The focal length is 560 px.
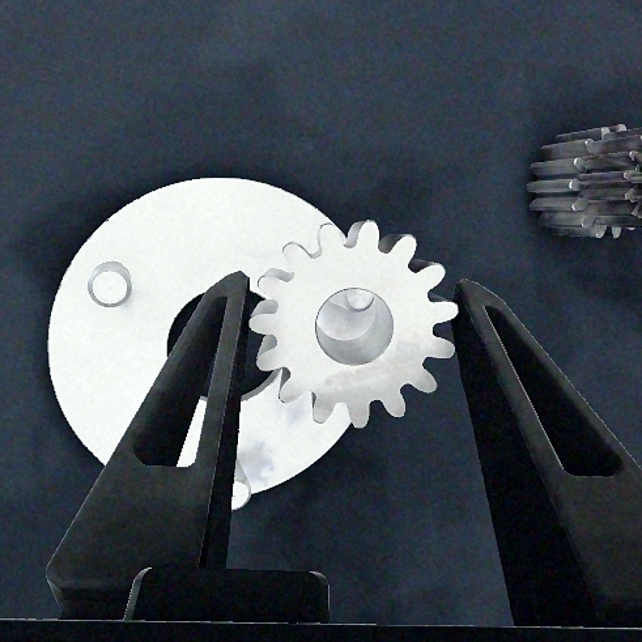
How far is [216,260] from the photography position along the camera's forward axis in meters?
0.225

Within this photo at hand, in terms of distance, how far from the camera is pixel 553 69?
0.269m

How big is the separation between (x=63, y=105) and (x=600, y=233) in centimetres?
23.3

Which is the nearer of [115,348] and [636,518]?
[636,518]

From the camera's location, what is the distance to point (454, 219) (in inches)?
10.48

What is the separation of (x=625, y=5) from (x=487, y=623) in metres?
0.334

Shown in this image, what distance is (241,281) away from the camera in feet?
0.377

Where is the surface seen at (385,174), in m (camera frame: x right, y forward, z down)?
(0.029, 0.251, -0.065)

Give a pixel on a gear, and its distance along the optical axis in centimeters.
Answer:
(604, 204), 24.4 centimeters

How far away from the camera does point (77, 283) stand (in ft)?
0.688

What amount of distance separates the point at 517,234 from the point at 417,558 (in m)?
0.175

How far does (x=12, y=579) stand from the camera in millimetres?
230

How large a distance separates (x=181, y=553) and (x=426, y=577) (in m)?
0.271

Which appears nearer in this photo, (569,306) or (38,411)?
(38,411)

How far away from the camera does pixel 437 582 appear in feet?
0.994

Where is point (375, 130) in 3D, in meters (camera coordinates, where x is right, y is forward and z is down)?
(0.024, 0.245, -0.084)

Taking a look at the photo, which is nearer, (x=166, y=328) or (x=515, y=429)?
(x=515, y=429)

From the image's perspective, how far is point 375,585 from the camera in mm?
290
